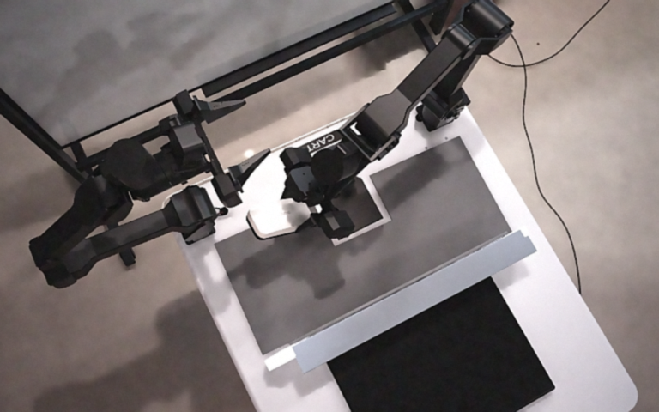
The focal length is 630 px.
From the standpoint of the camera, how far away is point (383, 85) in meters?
2.22

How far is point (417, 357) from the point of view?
1.23 meters

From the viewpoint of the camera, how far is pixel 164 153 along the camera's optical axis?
0.93 metres

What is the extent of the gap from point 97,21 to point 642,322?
1852 millimetres

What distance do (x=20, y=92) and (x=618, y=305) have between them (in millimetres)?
1857

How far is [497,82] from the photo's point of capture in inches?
88.91

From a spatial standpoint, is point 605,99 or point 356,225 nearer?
point 356,225

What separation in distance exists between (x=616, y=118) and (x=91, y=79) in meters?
1.78

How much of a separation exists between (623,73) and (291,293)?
169.5 centimetres

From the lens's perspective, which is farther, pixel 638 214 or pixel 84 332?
pixel 638 214

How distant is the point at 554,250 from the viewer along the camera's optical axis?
210.2 centimetres

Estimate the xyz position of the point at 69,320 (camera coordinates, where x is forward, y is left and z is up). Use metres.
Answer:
(1.929, 0.802, -0.353)

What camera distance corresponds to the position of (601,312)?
2054mm

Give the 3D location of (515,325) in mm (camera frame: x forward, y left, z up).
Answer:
(1260, -374, -241)

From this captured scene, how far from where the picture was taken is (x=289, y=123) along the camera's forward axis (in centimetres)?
215.9

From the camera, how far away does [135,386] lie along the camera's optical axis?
1.89m

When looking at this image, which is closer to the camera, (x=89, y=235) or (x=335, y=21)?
(x=335, y=21)
